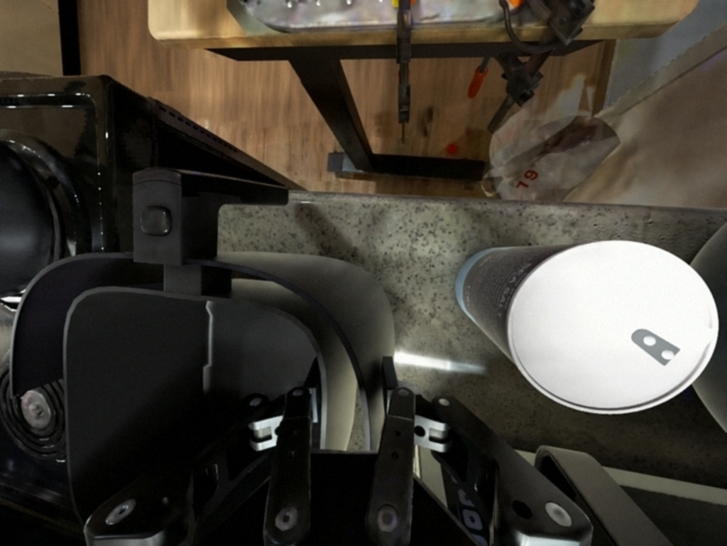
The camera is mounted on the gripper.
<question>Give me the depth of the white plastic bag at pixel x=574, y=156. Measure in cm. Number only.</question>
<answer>66.7</answer>
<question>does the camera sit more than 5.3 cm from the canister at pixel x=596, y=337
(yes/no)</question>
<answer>yes</answer>
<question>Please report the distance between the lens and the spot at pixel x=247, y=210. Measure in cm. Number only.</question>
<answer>28.8</answer>
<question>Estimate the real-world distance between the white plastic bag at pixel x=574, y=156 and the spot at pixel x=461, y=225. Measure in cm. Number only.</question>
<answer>72.6</answer>
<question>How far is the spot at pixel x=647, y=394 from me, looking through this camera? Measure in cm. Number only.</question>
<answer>11.1</answer>
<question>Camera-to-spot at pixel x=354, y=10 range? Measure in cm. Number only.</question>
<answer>28.4</answer>
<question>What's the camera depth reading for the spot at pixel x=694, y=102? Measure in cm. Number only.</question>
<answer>46.5</answer>
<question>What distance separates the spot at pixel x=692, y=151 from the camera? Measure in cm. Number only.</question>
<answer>46.0</answer>
